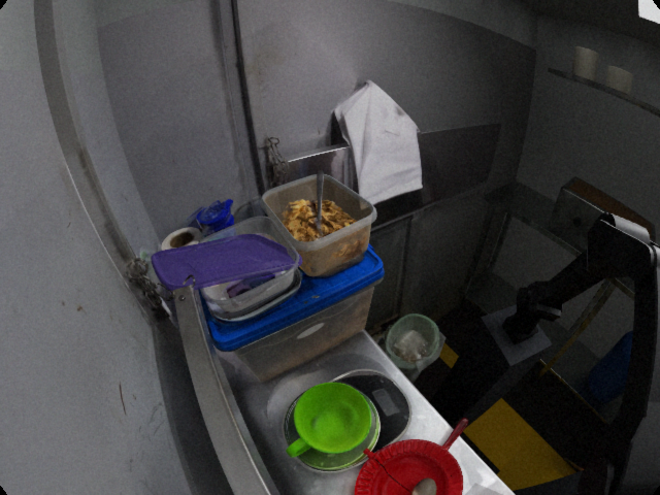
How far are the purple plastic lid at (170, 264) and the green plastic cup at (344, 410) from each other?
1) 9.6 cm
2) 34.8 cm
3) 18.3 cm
2)
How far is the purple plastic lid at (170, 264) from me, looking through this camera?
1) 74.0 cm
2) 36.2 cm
2)
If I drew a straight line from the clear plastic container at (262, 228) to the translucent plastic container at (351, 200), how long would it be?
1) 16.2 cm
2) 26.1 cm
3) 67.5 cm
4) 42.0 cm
1)
